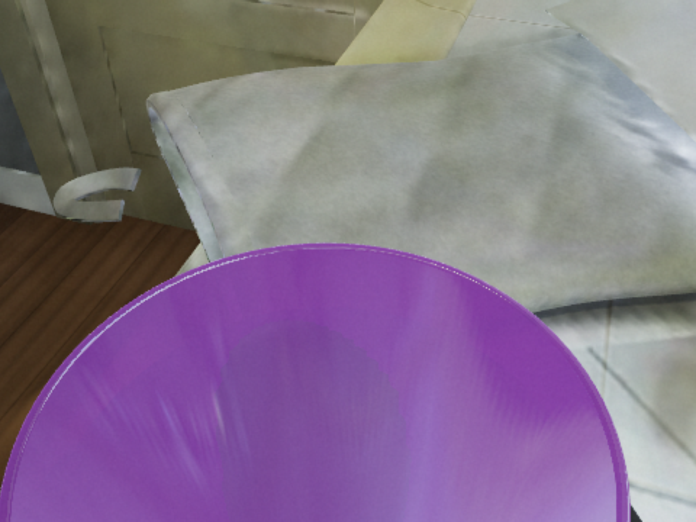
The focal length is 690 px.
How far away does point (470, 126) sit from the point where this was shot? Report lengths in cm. Point (470, 126) sits about 31.5 cm away.
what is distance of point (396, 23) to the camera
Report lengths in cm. Point (396, 23) sits about 43.4 cm away.
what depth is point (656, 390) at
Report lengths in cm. Point (656, 390) sits about 23.7 cm away.
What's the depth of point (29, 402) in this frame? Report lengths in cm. Around 135.0 cm.
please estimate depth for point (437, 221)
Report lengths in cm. The camera is 26.6 cm from point (437, 221).
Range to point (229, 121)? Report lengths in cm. Close to 28.3 cm.
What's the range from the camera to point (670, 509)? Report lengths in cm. Depth: 20.5 cm.
